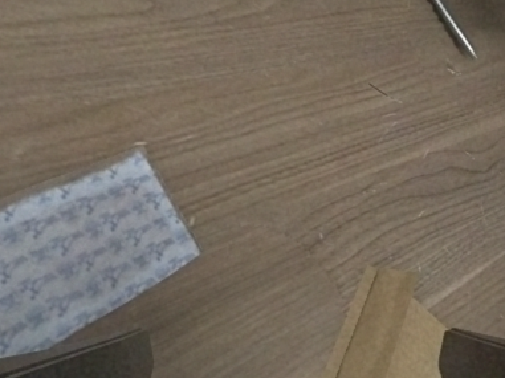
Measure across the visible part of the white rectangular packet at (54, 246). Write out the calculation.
Actual span ~ 7.2 cm
Edge pixels: (31, 185), (85, 326)
Span in pixels = sqrt((85 - 31)**2 + (326 - 185)**2) = 151 px
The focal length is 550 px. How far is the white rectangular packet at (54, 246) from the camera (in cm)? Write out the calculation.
Distance = focal length * actual span / span in pixels = 550 * 7.2 / 151 = 26.2 cm
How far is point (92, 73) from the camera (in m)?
0.312
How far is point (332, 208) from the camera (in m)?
0.381
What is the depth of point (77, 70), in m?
0.307
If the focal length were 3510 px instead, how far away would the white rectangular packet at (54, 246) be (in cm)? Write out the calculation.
Distance = focal length * actual span / span in pixels = 3510 * 7.2 / 151 = 167.4 cm
